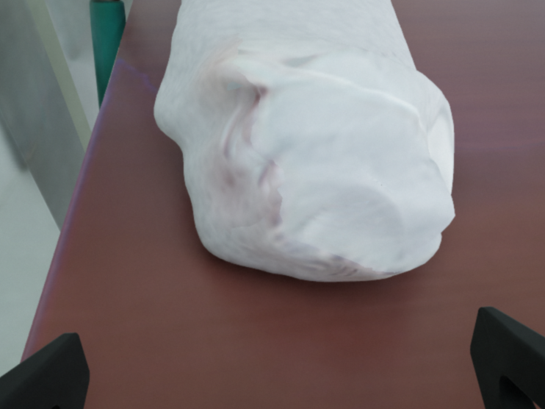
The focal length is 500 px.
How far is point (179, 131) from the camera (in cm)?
22.1
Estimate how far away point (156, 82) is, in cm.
33.5
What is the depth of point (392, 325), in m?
0.207
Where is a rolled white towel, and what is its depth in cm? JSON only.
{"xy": [272, 48], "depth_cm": 18.2}
